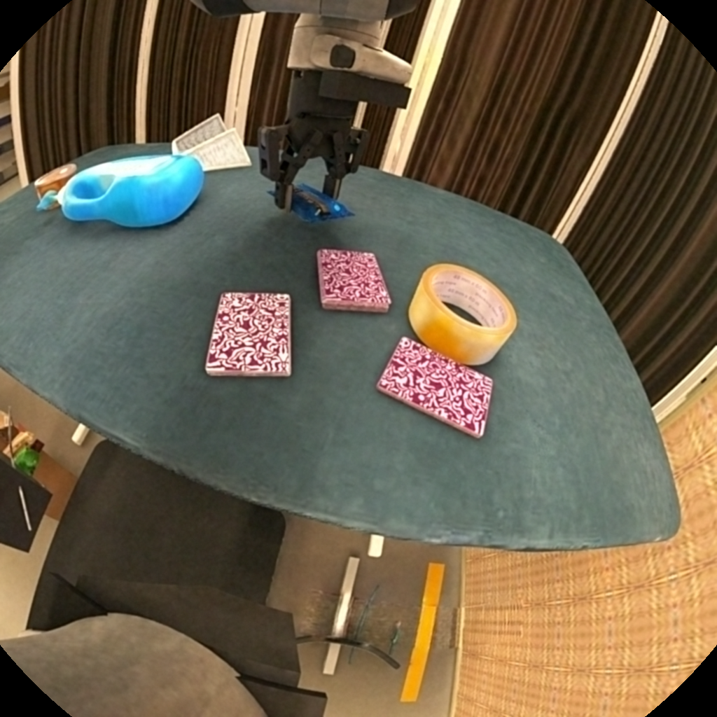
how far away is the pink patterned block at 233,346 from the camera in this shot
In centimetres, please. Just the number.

23.0

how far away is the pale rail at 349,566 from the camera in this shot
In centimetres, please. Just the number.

69.1

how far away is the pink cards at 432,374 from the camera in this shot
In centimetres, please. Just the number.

25.2

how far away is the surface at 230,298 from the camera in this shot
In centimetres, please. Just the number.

26.4

